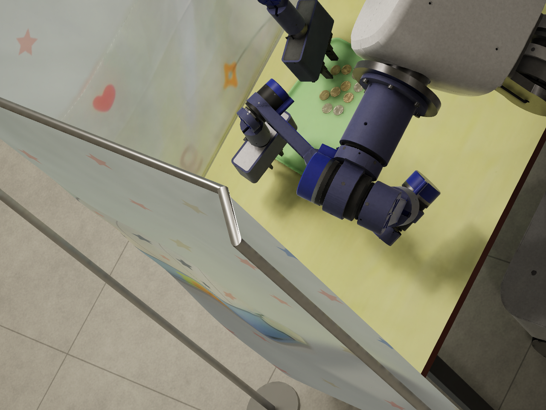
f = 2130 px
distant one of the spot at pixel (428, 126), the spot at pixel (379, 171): spot at pixel (428, 126)
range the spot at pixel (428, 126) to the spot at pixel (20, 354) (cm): 165
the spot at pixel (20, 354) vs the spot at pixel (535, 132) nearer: spot at pixel (535, 132)
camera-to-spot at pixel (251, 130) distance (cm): 418
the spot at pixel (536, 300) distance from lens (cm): 452
